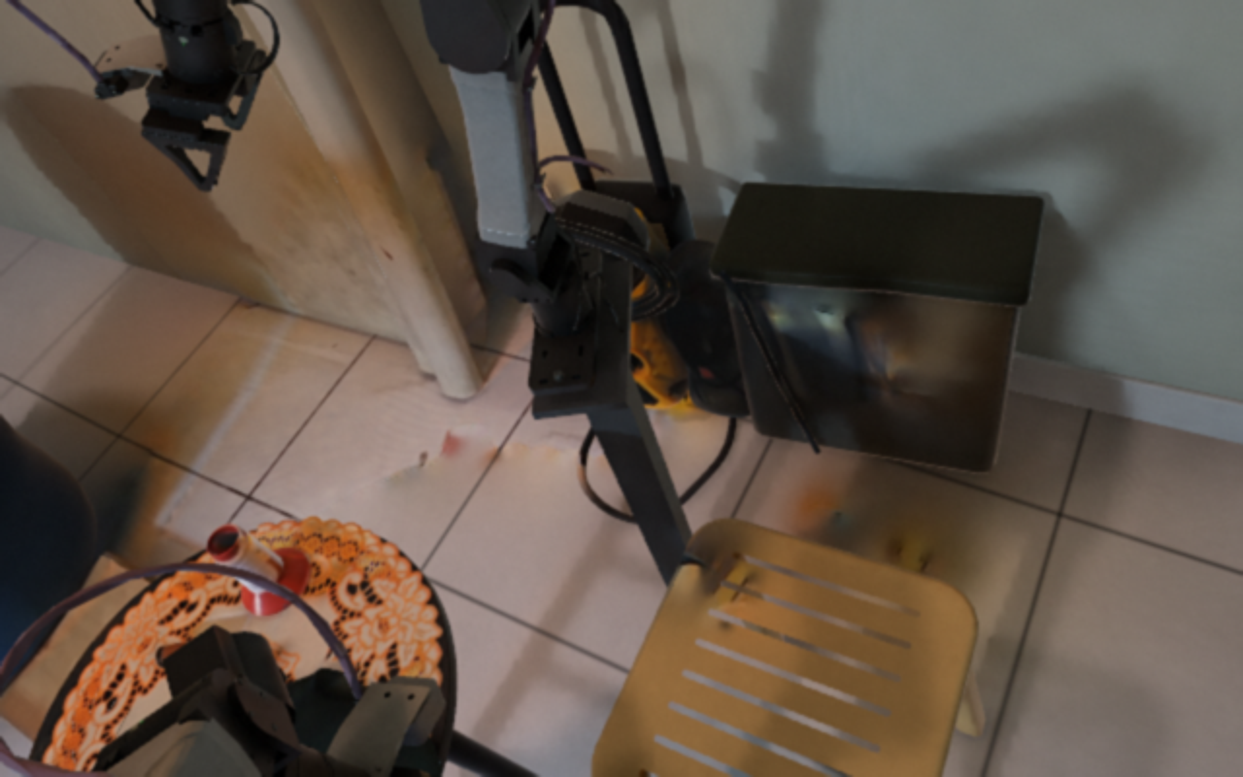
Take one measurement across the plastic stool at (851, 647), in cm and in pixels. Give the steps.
Real size ≈ 36.1 cm
Edge pixels: (640, 647), (976, 647)
Apparent size = 976 − 640 = 336 px
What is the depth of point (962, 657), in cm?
91.1
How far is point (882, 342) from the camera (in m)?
1.300
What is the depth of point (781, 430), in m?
1.583
